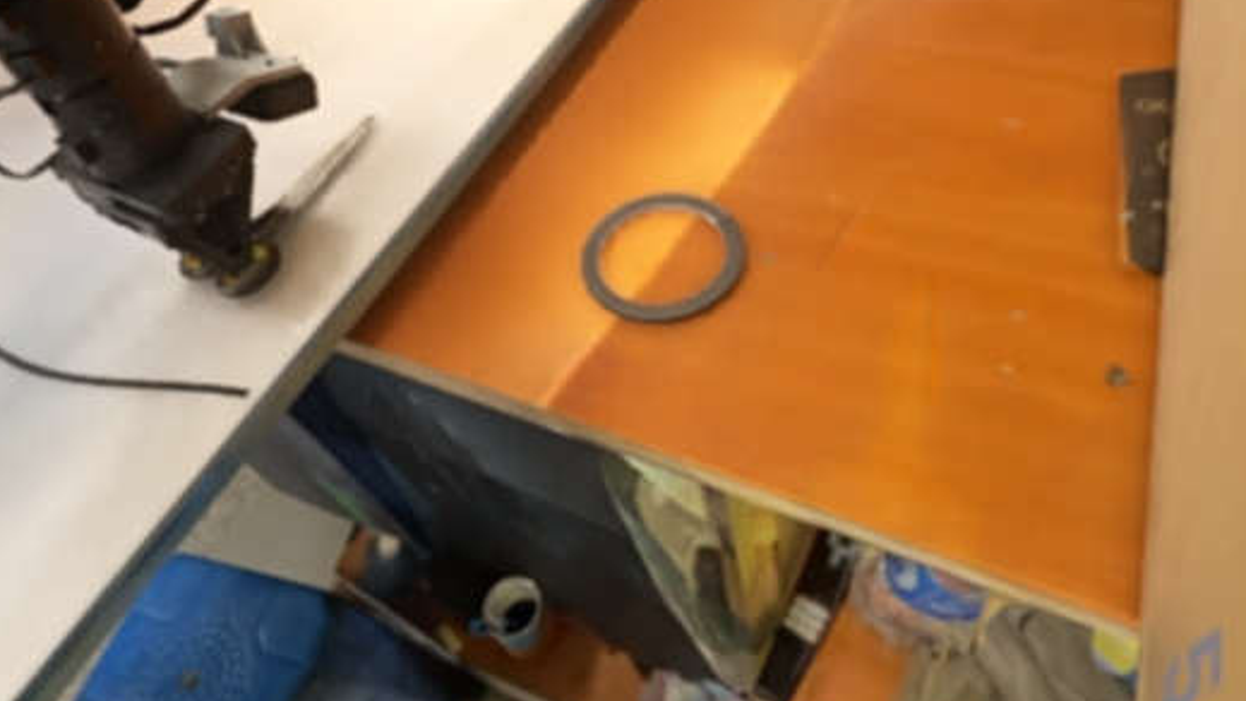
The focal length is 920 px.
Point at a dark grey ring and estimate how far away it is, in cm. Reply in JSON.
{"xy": [615, 303], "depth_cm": 52.1}
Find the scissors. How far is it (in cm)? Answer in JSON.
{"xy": [306, 186], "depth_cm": 59.1}
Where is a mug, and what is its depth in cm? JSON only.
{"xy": [507, 622], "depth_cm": 146.4}
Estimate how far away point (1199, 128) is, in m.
0.48
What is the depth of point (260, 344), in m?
0.52
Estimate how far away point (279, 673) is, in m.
1.10
